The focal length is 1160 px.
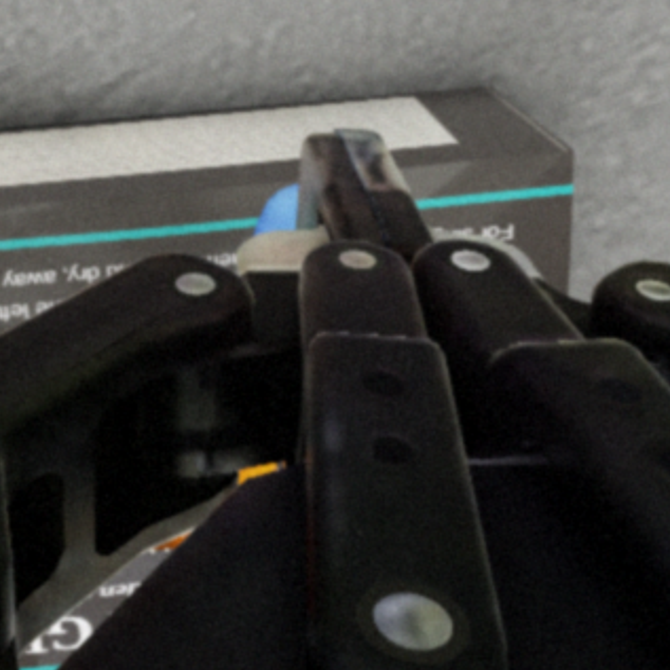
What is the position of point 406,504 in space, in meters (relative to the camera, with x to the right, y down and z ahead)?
(0.005, 0.012, 0.086)

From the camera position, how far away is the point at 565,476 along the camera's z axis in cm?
9.8

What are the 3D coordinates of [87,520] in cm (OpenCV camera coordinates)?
(-2.4, 1.8, 11.1)

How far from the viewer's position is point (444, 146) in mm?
261

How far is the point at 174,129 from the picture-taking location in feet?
0.915

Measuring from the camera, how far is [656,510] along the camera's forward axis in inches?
3.53

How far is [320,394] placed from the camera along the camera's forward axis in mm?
97

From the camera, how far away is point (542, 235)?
262 mm

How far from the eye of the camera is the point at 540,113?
1.019 ft

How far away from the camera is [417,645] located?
74 mm

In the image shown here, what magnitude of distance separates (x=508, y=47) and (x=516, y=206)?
0.206 ft

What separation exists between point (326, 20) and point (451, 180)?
0.064m

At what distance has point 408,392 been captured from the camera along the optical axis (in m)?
0.098

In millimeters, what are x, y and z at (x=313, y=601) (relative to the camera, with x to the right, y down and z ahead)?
(-2, 17, 79)
